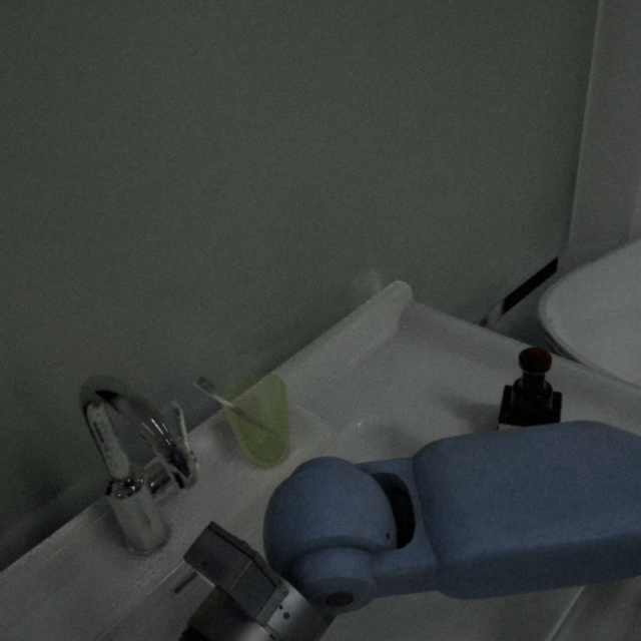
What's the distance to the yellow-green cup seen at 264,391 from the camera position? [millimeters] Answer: 743
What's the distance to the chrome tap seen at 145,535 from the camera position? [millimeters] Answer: 643
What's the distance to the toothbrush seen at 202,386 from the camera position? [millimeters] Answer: 626
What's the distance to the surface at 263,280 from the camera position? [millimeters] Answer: 936
